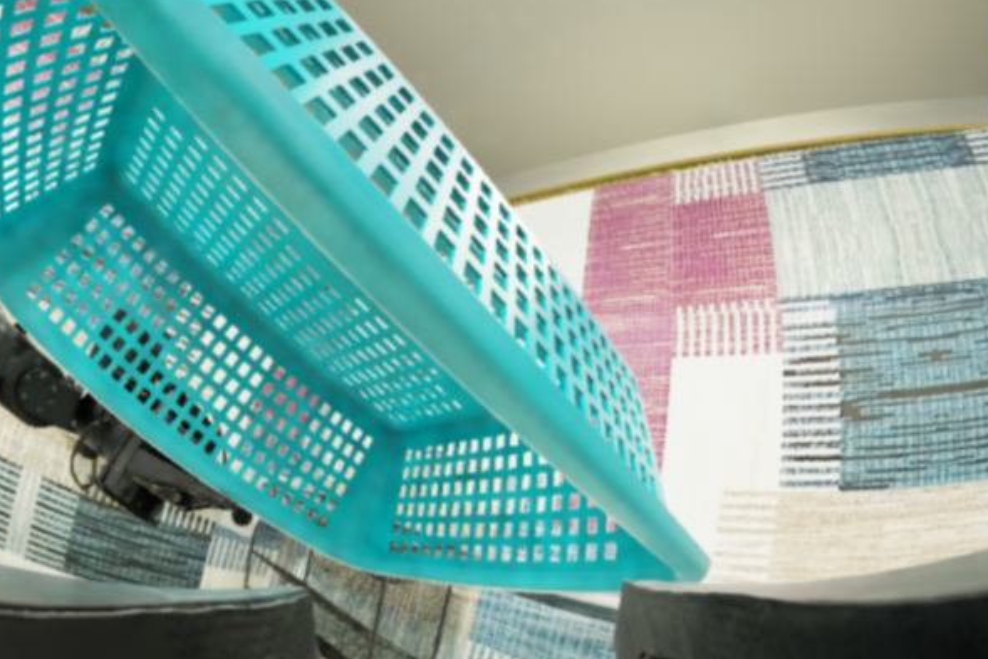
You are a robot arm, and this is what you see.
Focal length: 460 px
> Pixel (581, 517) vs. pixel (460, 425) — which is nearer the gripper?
pixel (581, 517)
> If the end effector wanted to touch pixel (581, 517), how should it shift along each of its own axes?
5.7 cm to the right, 3.4 cm down, 16.0 cm forward
